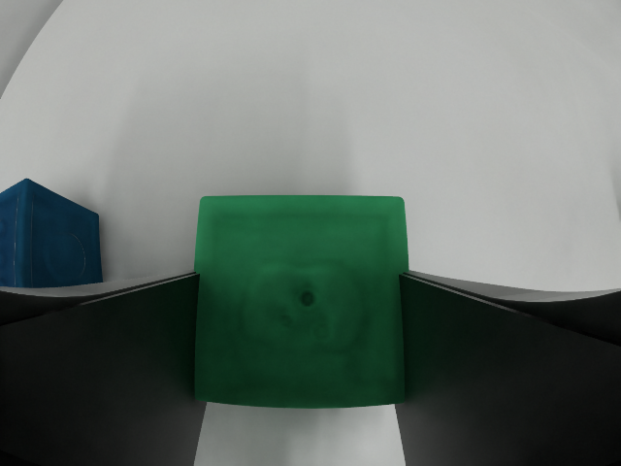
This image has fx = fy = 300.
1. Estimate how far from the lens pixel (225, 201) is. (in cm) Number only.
7.4
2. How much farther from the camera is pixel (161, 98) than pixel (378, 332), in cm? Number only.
7.6
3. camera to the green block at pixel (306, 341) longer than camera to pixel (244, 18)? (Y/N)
N
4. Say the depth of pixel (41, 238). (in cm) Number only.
8.2
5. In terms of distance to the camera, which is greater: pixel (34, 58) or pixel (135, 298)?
pixel (34, 58)
